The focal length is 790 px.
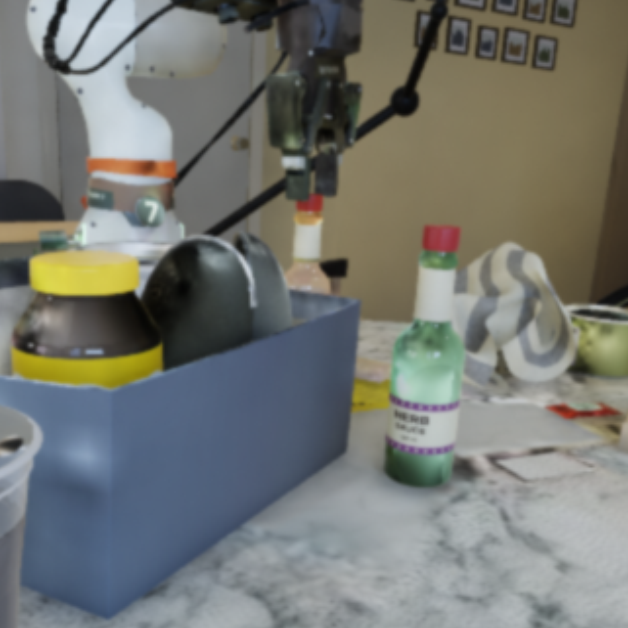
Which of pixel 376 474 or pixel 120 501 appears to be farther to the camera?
pixel 376 474

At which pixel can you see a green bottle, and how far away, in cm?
[411,396], 52.3 cm

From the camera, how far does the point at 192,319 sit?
43.9 centimetres

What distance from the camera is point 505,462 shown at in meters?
0.593

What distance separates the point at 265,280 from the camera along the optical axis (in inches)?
17.66

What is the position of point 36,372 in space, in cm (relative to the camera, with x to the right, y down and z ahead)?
(-13.9, 2.9, 39.1)

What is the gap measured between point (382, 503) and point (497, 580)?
104mm

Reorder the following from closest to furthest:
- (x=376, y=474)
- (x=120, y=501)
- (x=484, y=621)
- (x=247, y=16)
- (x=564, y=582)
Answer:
(x=120, y=501) → (x=484, y=621) → (x=564, y=582) → (x=376, y=474) → (x=247, y=16)

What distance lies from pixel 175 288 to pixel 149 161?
661 mm

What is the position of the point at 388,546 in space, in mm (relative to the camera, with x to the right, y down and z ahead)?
(44, 137, 455)

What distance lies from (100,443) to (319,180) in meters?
0.460

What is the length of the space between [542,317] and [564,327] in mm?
32

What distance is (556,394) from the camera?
0.772 meters

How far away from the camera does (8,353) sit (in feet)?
2.208

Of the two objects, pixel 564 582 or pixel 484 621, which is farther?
pixel 564 582

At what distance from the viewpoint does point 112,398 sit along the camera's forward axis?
343 mm

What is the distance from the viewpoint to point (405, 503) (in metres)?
0.513

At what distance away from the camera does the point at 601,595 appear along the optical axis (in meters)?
0.417
